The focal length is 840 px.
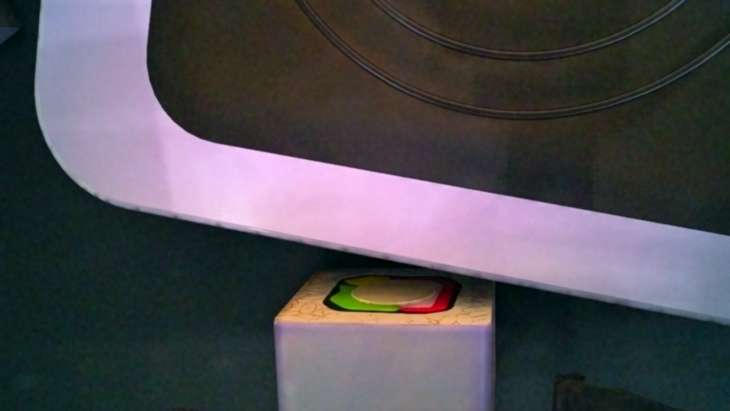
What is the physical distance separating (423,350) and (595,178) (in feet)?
0.13

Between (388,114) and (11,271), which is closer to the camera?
(388,114)

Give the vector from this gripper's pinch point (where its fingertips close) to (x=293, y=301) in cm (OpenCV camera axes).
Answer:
(-1.6, -1.9, 0.6)

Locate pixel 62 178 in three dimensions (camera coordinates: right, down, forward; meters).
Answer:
(-0.067, -0.006, 0.186)

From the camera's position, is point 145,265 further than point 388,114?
Yes

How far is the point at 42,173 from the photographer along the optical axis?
0.19 metres

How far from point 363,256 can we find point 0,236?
0.08 meters

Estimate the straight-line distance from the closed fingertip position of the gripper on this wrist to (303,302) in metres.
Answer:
0.02

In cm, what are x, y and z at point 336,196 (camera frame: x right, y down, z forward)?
(-0.5, -0.2, 14.2)

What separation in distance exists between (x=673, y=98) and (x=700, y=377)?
0.07 metres

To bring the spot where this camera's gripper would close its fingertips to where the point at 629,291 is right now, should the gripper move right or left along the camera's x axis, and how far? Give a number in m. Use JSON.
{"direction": "right", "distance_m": 0.040}

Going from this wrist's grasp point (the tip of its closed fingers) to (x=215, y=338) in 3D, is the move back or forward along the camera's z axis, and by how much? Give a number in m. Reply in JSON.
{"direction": "forward", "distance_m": 0.039}

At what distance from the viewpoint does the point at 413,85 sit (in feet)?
0.45

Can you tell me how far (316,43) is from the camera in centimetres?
13.7

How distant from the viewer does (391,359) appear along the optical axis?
5.55 inches

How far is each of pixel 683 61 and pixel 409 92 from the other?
0.04 m

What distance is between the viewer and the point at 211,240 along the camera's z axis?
0.601 feet

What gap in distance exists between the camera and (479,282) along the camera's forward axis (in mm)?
164

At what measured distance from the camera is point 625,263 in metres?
0.14

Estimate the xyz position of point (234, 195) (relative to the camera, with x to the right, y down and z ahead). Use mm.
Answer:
(-22, -2, 145)

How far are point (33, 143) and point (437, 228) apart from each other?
0.10 meters

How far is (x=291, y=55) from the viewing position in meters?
0.14

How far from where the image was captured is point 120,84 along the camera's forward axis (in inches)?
5.68

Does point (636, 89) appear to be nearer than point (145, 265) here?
Yes
